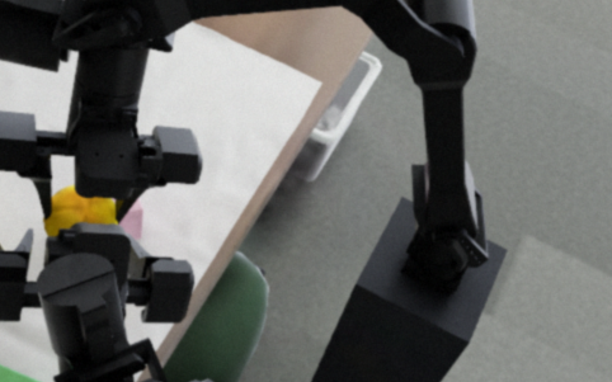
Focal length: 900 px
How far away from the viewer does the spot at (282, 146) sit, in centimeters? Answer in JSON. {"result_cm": 118.4}
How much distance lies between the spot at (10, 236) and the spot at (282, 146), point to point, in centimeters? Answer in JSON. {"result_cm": 35.5}
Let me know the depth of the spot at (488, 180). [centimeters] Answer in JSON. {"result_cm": 221.0}
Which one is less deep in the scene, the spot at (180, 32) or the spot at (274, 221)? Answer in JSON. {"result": "spot at (180, 32)"}
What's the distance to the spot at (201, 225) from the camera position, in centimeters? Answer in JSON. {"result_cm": 109.2}
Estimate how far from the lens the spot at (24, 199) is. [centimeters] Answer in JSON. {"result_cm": 106.9}
